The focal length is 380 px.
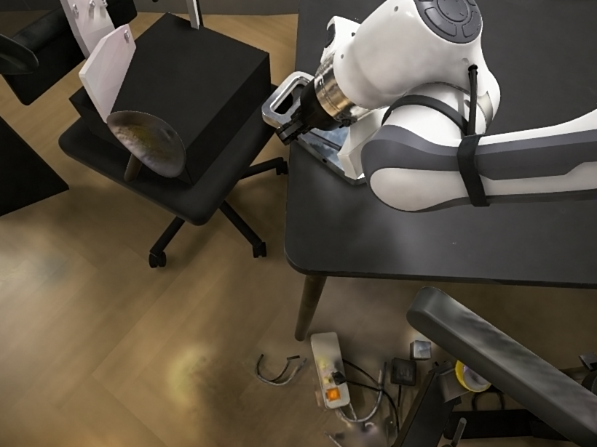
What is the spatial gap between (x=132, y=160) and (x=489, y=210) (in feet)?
2.327

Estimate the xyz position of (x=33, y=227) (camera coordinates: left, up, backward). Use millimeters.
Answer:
(974, -15, -1382)

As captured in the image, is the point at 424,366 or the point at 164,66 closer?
the point at 164,66

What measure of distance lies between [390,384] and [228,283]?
60.5 cm

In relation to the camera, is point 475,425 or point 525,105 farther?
point 475,425

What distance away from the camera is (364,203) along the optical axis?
0.614 metres

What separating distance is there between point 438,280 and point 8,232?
150.0 centimetres

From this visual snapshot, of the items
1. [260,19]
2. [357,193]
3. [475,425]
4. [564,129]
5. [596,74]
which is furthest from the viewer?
[260,19]

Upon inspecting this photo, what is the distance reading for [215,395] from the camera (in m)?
1.158

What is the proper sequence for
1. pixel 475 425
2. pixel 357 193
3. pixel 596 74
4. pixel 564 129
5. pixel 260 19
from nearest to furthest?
pixel 564 129, pixel 357 193, pixel 596 74, pixel 475 425, pixel 260 19

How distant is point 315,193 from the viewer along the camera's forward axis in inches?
24.41

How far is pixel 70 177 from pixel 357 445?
139.0 cm

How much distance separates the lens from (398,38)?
1.110ft

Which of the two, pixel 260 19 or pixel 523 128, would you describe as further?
pixel 260 19

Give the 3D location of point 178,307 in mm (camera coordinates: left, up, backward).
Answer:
(401, -277, -1269)

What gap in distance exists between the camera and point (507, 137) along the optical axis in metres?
0.301

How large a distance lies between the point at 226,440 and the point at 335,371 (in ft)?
1.196

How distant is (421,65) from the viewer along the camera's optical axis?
34.9 cm

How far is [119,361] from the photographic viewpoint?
3.910ft

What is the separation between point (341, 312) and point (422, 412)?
886 mm

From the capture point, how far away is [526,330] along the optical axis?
1262 millimetres

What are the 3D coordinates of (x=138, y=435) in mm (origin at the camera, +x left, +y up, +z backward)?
(459, -609, -1108)

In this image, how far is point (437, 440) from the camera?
0.384 m
